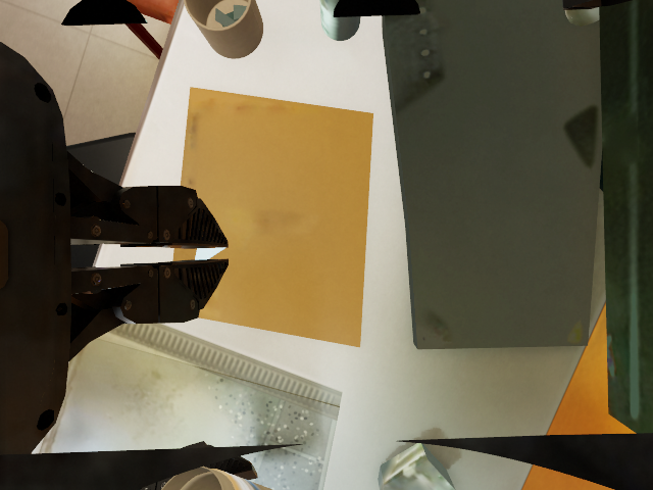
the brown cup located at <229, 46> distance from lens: 28.7 centimeters.
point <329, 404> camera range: 32.6 centimeters.
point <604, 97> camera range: 24.6 centimeters.
